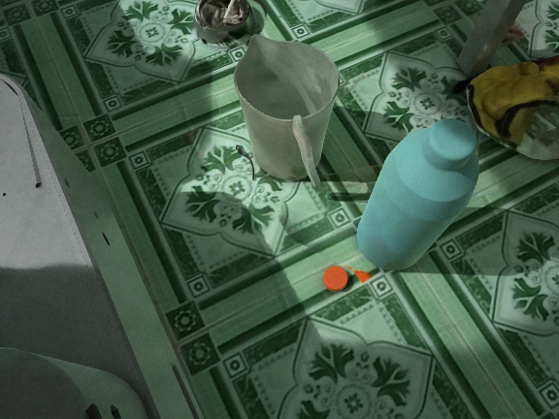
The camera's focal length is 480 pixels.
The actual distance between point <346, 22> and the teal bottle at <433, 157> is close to 18 inches.
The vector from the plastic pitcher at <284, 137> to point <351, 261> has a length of 7 inches.
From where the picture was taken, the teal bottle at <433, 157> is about 15 inches away.
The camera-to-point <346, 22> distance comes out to 30 inches.
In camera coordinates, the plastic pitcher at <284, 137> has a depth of 21 inches.
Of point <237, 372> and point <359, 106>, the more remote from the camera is point <359, 106>.
